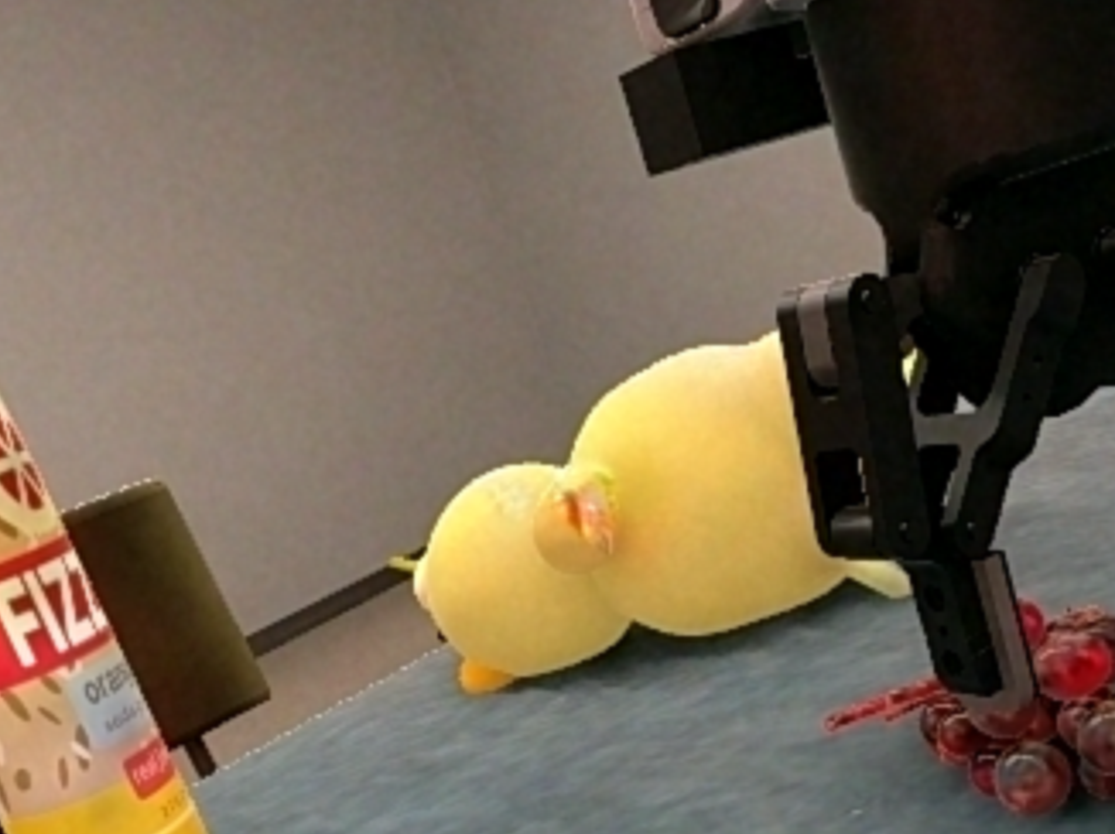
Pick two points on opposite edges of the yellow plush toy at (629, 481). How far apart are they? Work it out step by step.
True size ≈ 9.5 cm
Edges: (609, 393), (663, 632)
Apparent size = √((663 - 609)² + (632 - 393)²) = 245 px
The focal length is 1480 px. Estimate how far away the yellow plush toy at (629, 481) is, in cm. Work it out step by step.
Distance from the camera = focal length × true size / apparent size = 1480 × 9.5 / 245 = 57.4 cm
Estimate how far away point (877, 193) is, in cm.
32.1
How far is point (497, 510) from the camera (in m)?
0.584
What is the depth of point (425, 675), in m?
0.662
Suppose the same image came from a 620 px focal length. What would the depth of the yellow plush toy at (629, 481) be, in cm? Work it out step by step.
Distance from the camera = focal length × true size / apparent size = 620 × 9.5 / 245 = 24.0 cm
